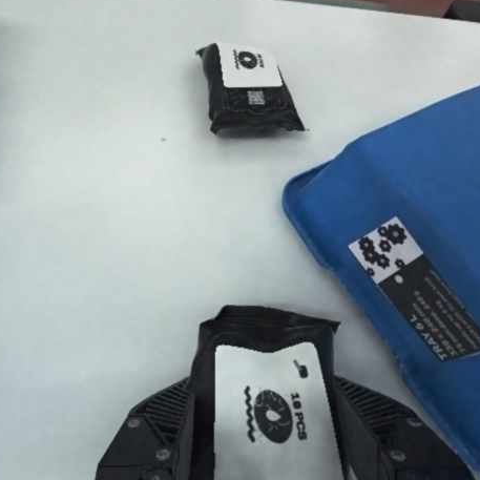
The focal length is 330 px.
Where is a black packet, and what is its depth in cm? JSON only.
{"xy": [245, 101], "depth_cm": 28.8}
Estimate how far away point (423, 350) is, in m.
0.203
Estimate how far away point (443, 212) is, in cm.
18.6
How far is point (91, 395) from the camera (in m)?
0.187
